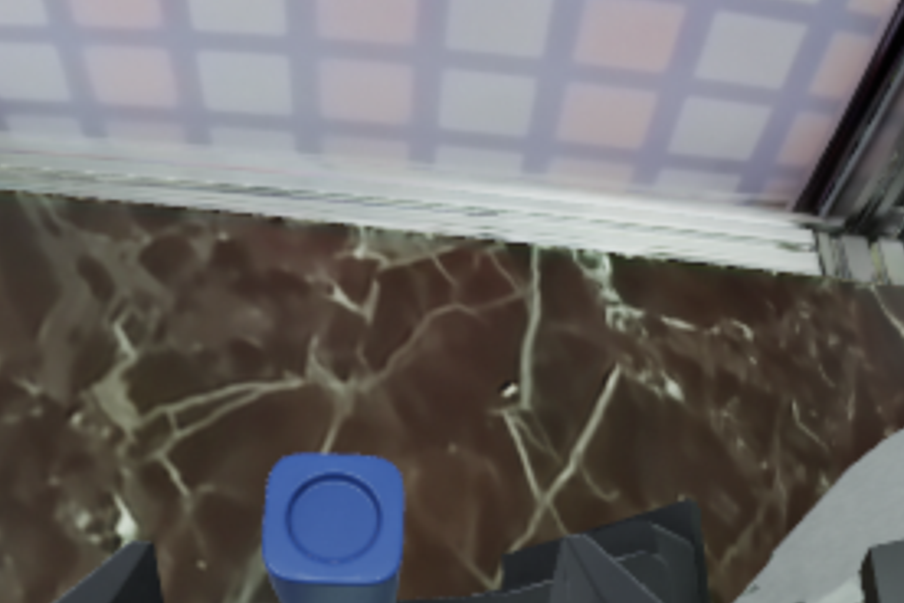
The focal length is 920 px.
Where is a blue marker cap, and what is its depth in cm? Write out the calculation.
Location: (339, 542)
Opposite edges: (262, 552), (402, 552)
Size in pixels = 402 - 262 = 140 px
True size ≈ 1.5 cm
Distance from the camera = focal length · true size / size in pixels = 920 · 1.5 / 140 = 9.9 cm
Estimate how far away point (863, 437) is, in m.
0.458
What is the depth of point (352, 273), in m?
0.519
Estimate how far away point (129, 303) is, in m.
0.506
